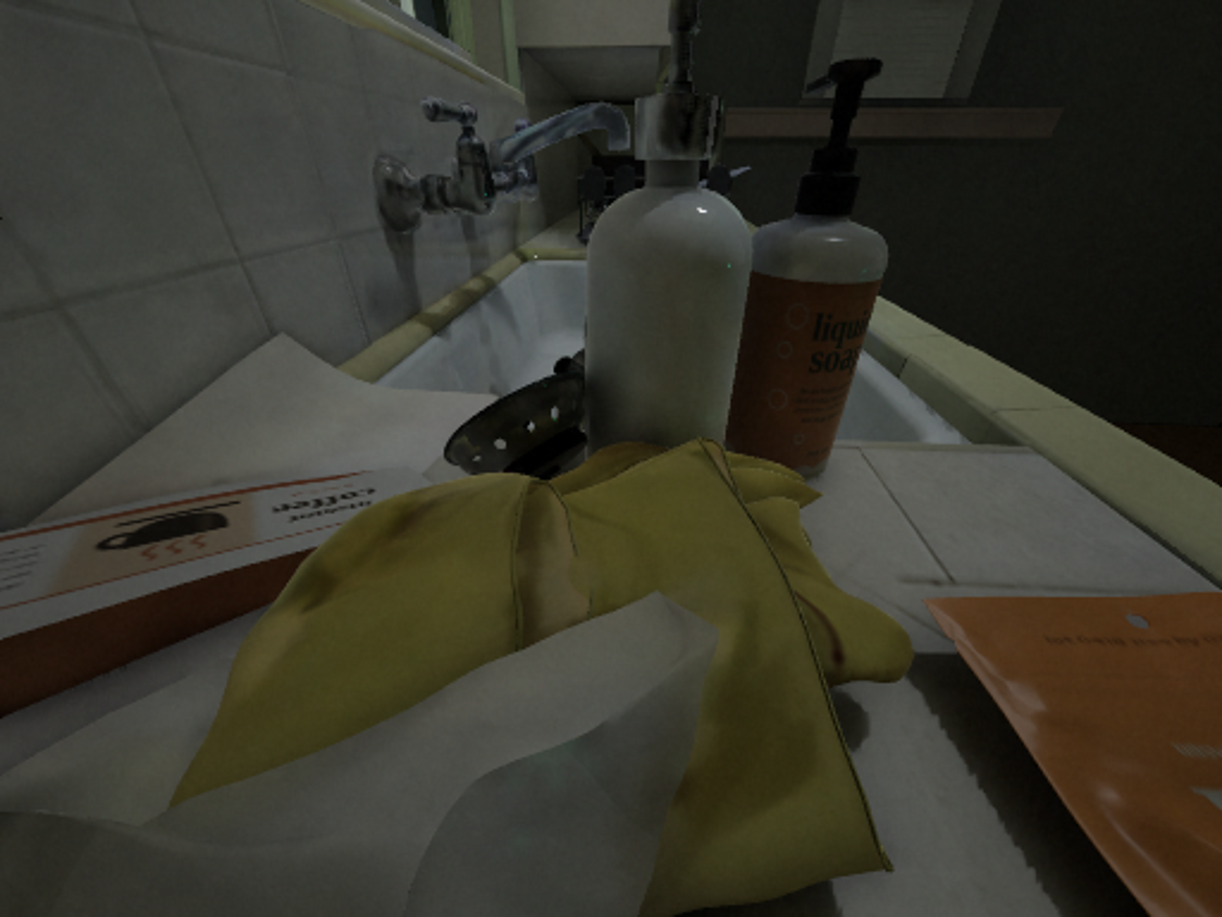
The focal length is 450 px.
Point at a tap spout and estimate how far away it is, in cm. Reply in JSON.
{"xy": [545, 134], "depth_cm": 50.5}
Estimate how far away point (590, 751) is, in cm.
8.0
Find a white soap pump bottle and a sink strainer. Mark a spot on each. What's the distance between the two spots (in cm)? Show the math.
White soap pump bottle: at (638, 244), depth ≈ 16.7 cm
Sink strainer: at (559, 440), depth ≈ 20.0 cm
Offset across the image ≈ 7.9 cm
Depth offset = 20.0 - 16.7 = 3.3 cm
Total distance = √(offset across the image² + depth offset²) = √(7.9² + 3.3²) = 8.6 cm
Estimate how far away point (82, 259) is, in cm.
21.0
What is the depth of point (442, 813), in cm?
6.5
